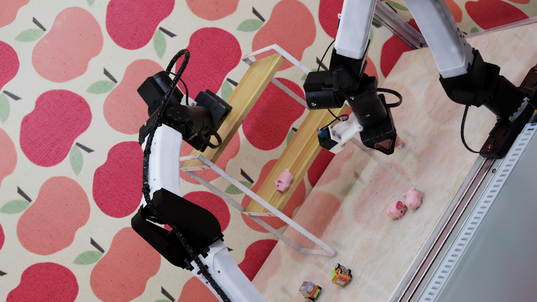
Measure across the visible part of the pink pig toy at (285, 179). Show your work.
Real size: about 4.2 cm
Endpoints: (276, 188), (291, 174)
Size in the image = sqrt((291 - 276)^2 + (188 - 174)^2) = 21 px
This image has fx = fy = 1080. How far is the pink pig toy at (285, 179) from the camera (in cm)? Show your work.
Depth = focal length * real size / size in the image = 1080 * 4.2 / 21 = 216.0 cm
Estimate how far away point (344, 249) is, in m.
2.237
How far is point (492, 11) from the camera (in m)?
2.400
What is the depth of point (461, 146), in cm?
208.0
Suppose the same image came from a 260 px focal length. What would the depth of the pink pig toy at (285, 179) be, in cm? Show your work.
Depth = focal length * real size / size in the image = 260 * 4.2 / 21 = 52.0 cm
